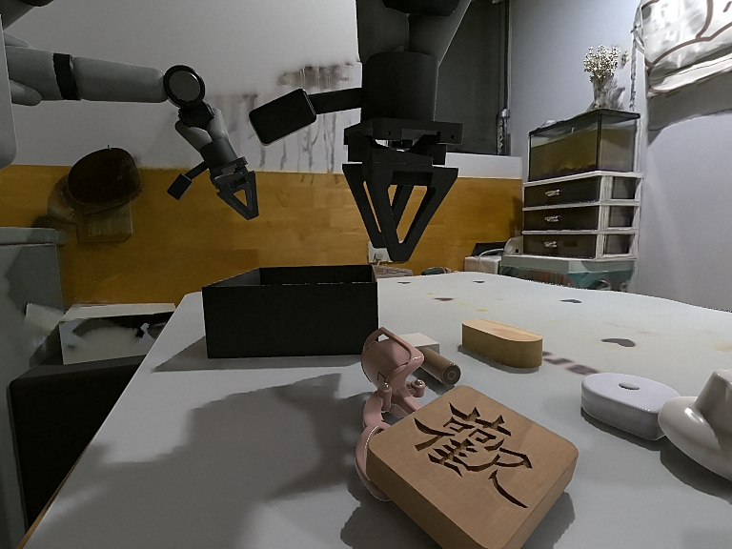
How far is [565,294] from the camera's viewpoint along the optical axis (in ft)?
2.134

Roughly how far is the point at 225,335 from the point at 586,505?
302 mm

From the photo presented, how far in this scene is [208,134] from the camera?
671mm

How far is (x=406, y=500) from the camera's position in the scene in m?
0.143

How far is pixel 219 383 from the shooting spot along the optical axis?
0.300 metres

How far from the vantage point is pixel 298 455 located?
0.657ft

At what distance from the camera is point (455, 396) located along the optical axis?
0.194m

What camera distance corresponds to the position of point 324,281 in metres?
0.543

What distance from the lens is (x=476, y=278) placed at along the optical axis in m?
0.879

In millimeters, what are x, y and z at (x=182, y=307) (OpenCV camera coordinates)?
(-302, 54, 626)

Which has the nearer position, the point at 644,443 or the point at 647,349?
the point at 644,443

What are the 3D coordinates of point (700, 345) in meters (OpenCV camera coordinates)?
(0.317, 0.067, 0.361)

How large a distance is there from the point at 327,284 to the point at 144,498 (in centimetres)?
21.3

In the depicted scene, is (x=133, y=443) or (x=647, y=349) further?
(x=647, y=349)

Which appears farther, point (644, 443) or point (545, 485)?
point (644, 443)

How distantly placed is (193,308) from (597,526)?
597 mm

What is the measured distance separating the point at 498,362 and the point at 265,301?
21.6cm
